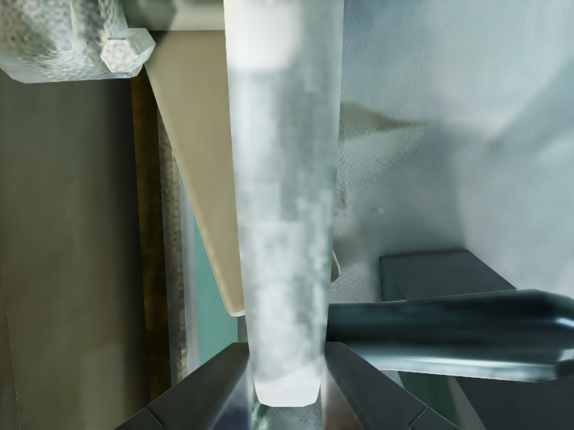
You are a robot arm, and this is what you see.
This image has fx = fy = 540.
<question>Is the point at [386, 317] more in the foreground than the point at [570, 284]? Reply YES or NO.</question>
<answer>YES</answer>
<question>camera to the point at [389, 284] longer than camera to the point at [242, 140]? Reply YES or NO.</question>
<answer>YES</answer>
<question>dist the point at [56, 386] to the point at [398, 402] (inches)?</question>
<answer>7.2 in</answer>
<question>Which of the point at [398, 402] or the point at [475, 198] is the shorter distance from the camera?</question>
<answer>the point at [398, 402]</answer>
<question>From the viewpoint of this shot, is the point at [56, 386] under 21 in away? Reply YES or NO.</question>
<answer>YES</answer>
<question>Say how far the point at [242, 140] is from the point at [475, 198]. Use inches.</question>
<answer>32.9 in</answer>
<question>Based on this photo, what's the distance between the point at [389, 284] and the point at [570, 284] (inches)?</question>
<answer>12.8 in</answer>
